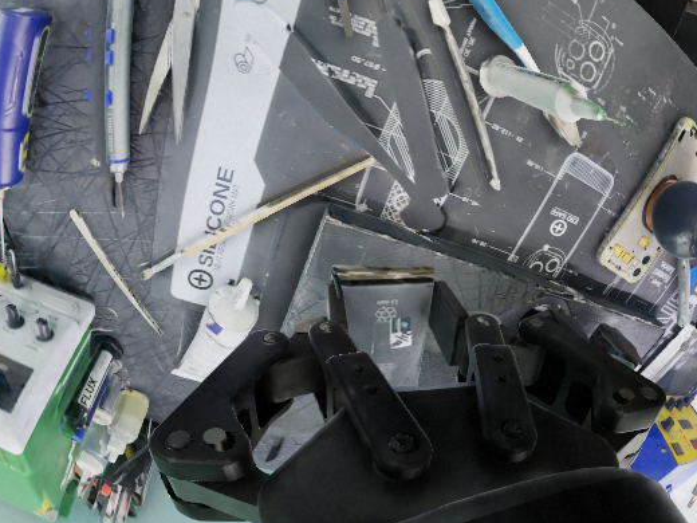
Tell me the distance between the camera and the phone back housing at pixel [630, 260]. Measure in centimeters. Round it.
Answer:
28 centimetres
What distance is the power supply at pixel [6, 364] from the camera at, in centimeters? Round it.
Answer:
20 centimetres
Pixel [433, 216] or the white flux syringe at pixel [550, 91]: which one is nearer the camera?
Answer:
the white flux syringe at pixel [550, 91]
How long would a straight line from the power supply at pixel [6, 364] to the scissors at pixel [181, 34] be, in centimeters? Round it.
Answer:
26 centimetres
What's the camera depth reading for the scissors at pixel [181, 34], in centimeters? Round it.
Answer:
18 centimetres
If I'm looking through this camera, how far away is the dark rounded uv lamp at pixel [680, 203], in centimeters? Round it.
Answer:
21 centimetres
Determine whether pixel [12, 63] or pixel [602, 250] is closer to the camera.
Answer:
pixel [12, 63]
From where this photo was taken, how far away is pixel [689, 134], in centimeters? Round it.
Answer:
22 centimetres
